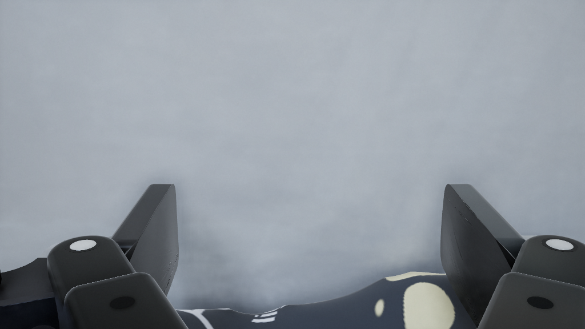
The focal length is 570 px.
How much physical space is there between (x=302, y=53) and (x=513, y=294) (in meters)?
0.080

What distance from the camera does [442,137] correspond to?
15.5 cm

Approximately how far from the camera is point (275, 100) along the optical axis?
14.2cm

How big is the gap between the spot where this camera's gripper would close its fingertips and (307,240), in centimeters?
2.4

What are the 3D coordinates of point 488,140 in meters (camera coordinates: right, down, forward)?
(0.055, -0.007, 0.157)

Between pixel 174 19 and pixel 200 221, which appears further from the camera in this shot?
pixel 200 221

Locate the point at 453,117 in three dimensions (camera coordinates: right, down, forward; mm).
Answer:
(43, -13, 151)

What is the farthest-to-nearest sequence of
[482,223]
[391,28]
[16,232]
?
[16,232], [391,28], [482,223]

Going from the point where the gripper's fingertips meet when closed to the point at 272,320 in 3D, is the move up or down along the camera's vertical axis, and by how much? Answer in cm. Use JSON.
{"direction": "down", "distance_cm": 3.6}

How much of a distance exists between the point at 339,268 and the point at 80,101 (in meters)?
0.093

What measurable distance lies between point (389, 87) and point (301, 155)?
30 mm

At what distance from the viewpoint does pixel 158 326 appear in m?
0.066

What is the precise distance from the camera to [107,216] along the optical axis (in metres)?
0.158

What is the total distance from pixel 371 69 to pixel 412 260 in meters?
0.072

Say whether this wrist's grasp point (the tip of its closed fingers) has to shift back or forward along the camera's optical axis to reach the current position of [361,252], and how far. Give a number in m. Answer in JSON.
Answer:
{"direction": "forward", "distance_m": 0.028}

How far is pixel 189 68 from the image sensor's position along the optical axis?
134 millimetres

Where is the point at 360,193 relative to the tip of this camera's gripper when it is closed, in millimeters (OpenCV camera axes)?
(15, -4, 14)

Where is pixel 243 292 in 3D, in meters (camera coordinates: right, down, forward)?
(-0.016, 0.041, 0.183)

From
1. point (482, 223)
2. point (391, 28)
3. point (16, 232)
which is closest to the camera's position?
point (482, 223)

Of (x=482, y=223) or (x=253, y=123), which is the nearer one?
(x=482, y=223)

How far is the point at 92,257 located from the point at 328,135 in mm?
75

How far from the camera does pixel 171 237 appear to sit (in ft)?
0.443

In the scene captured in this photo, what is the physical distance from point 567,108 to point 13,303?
0.140 m

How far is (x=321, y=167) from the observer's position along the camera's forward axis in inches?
6.15

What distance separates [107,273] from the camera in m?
0.087

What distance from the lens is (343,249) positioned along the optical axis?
17.6 cm
